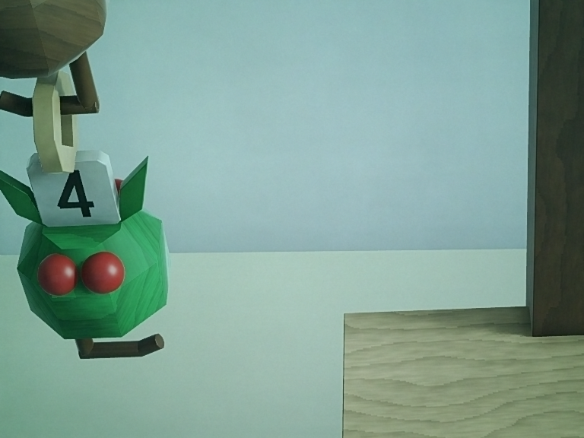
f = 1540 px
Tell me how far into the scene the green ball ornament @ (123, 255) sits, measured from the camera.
Approx. 384 mm.

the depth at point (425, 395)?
Approx. 388 mm.

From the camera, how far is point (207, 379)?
Approx. 608 mm.

